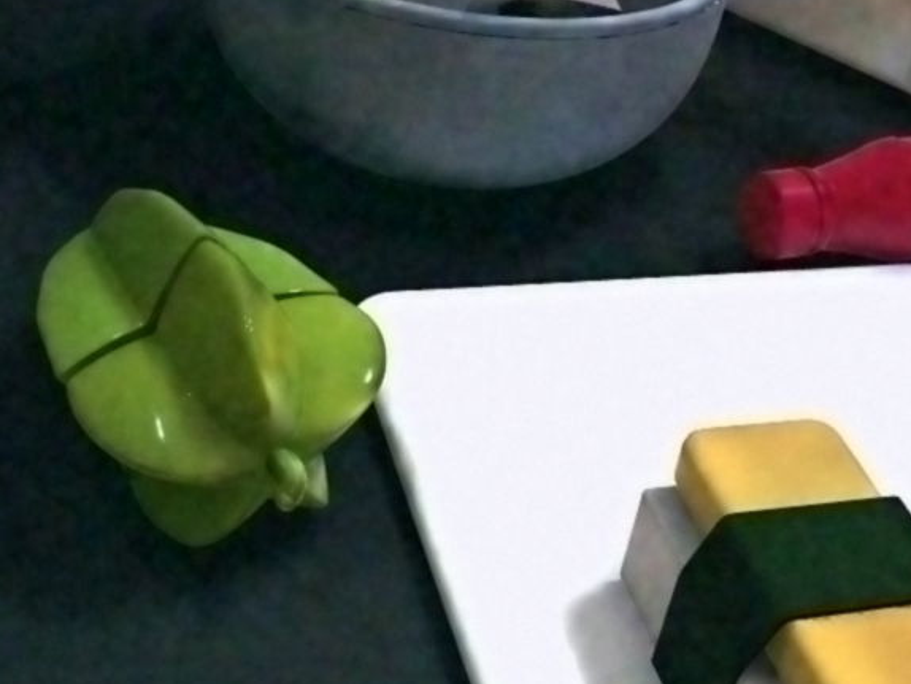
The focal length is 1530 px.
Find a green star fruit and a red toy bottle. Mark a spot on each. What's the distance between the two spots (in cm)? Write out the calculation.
Green star fruit: at (162, 399), depth ≈ 23.8 cm
Red toy bottle: at (856, 195), depth ≈ 33.7 cm
Difference in the image plane ≈ 14.0 cm
Depth difference = 33.7 - 23.8 = 9.9 cm
Total distance = √(difference in the image plane² + depth difference²) = √(14.0² + 9.9²) = 17.1 cm
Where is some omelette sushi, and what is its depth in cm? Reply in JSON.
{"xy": [783, 580], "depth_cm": 21.7}
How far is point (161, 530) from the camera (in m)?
0.260
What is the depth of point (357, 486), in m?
0.275
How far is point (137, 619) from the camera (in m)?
0.245
